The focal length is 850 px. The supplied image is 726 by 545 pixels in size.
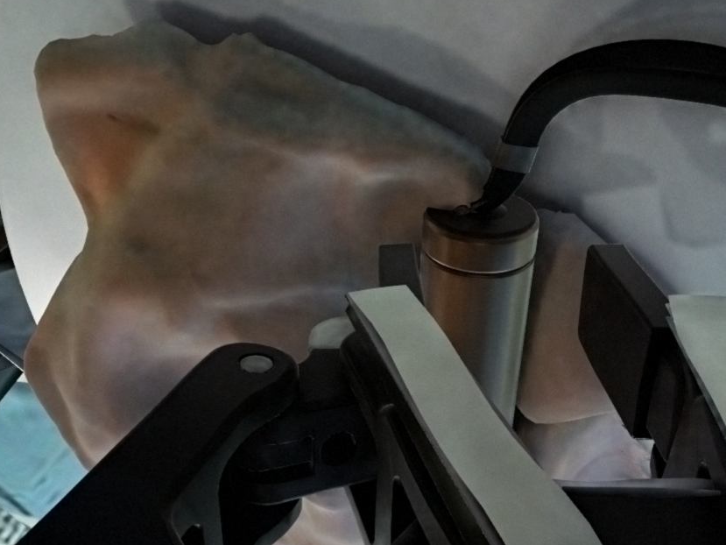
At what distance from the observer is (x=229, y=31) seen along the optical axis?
0.203 meters

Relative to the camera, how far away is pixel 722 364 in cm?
10.7

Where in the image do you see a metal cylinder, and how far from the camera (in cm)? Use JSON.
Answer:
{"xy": [468, 284], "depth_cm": 18.5}

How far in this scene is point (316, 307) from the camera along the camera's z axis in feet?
0.636

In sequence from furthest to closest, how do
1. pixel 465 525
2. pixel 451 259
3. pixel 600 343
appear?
pixel 451 259 > pixel 600 343 > pixel 465 525

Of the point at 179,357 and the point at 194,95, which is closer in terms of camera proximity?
the point at 194,95

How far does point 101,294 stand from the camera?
0.197 m

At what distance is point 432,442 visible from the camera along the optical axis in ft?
0.294

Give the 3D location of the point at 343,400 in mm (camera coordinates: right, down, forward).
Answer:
(-3, 18, 121)

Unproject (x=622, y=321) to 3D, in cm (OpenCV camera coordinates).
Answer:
(4.5, 0.8, 14.8)

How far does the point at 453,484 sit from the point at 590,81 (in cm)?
9.5

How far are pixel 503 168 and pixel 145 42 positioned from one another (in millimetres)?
87

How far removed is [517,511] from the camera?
7.9 centimetres

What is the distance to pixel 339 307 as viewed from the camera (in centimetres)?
19.6

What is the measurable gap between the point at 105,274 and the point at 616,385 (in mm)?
115

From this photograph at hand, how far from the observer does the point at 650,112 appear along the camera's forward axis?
0.558 ft

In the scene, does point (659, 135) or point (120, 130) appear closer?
point (659, 135)

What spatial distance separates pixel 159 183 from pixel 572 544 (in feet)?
0.450
